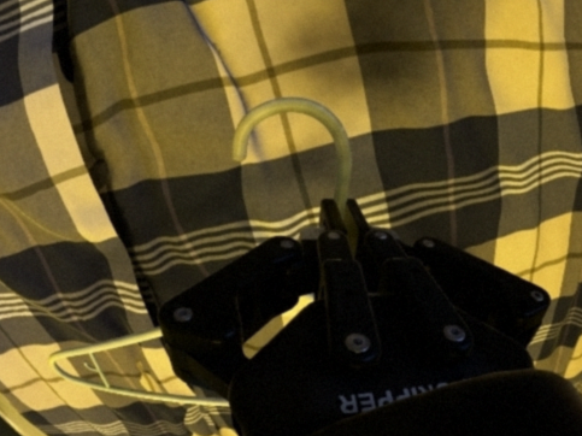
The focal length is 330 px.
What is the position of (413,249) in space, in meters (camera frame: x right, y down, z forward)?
(0.047, 0.012, 0.120)

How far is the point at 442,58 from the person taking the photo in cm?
25.2

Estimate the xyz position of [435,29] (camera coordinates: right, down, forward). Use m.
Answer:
(0.131, -0.166, 0.241)

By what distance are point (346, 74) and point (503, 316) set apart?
0.24m

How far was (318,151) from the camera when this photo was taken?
29.6 centimetres

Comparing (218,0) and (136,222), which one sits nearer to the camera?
(218,0)

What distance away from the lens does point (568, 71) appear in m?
0.27

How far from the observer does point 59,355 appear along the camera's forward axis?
21.1 cm

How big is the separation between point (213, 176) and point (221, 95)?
7.0 cm

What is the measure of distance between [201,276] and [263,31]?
258 mm

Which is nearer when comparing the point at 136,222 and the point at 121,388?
the point at 121,388

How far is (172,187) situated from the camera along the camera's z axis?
28.9 cm

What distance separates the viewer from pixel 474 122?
293 millimetres

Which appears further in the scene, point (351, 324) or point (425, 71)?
point (425, 71)

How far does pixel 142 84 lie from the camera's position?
0.23 meters

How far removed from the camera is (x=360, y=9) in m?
0.23

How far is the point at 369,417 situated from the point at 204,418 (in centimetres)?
56.6
